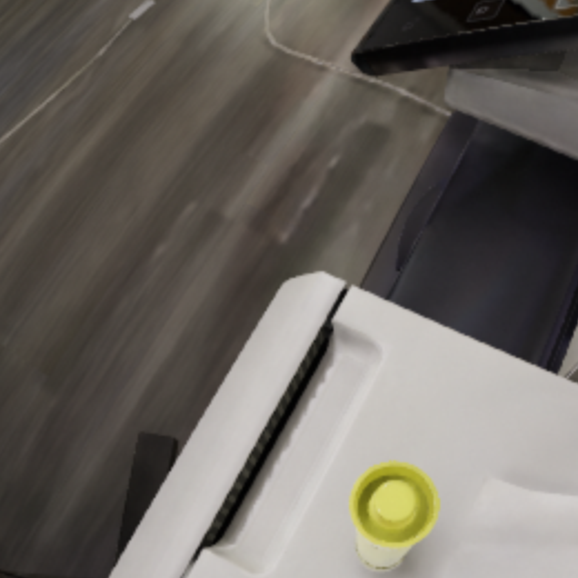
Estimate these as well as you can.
Input: i need the depth for pixel <536, 74>
(Unit: mm) Reply in plain English.
Output: Roughly 353 mm from the viewpoint.
Input: What's the depth of pixel <381, 421> in this frame, in mm? Reply in plain English.
Output: It's about 262 mm away.
Input: Depth to pixel <152, 410>, please. (Unit: mm) Reply in plain English.
Output: Estimated at 1306 mm.
Input: What's the distance from my viewpoint to pixel <370, 425>, in mm? Reply in plain English.
Output: Pixel <370, 425> sits about 261 mm away.
